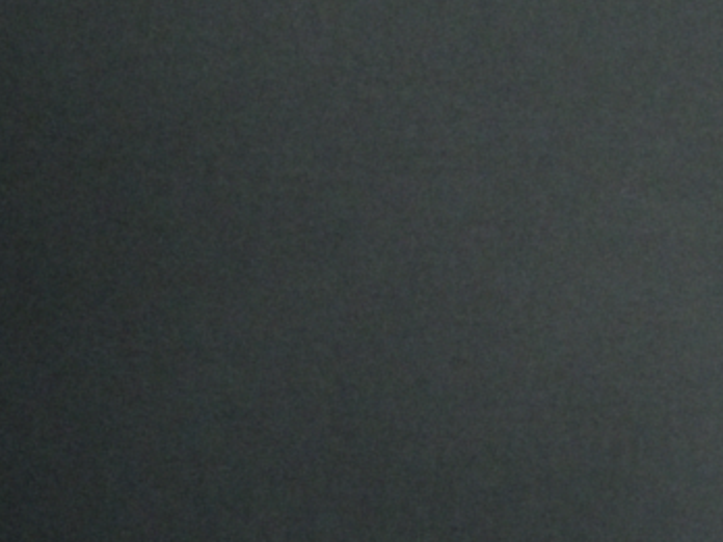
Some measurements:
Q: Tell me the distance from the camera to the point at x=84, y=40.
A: 0.095 m
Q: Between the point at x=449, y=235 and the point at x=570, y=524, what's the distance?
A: 0.016 m
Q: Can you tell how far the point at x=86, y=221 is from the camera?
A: 0.098 m
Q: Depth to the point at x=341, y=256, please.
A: 0.100 m
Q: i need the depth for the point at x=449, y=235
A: 0.100 m
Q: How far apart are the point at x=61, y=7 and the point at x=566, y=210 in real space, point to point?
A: 0.023 m
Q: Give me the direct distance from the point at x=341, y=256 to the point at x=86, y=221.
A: 0.011 m
